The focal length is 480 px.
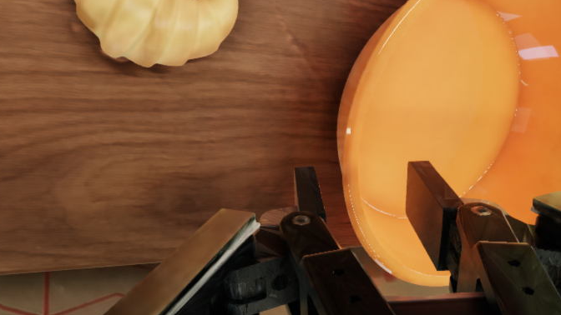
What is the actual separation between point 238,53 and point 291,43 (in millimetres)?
25

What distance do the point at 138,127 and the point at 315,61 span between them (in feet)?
0.275

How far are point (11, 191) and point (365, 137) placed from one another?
0.519 ft

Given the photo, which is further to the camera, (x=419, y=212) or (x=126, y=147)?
(x=126, y=147)

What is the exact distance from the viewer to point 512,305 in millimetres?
85

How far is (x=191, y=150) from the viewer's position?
8.12 inches

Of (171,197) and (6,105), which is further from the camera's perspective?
(171,197)

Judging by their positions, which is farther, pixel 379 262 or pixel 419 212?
pixel 379 262

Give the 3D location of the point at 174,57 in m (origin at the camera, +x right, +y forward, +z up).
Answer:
(-0.038, 0.172, 0.036)

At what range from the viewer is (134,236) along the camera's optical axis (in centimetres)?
20.8

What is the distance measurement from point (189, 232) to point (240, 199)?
28 millimetres

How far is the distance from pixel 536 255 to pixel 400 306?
30 mm

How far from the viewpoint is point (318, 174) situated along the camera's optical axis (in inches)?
9.37

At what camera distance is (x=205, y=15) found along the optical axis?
0.174 m

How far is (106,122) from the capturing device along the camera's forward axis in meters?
0.188

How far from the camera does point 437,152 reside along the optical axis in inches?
10.42

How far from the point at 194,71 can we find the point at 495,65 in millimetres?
168

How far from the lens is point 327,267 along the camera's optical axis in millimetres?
98

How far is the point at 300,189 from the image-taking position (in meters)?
0.149

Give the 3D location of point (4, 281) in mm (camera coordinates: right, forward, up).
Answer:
(-120, 207, -54)

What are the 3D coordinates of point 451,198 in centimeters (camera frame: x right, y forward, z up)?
(5.0, 13.9, -1.2)

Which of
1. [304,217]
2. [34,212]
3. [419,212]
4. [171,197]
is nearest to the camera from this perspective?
[304,217]

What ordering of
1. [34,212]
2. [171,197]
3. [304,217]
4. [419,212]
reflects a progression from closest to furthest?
[304,217] → [419,212] → [34,212] → [171,197]
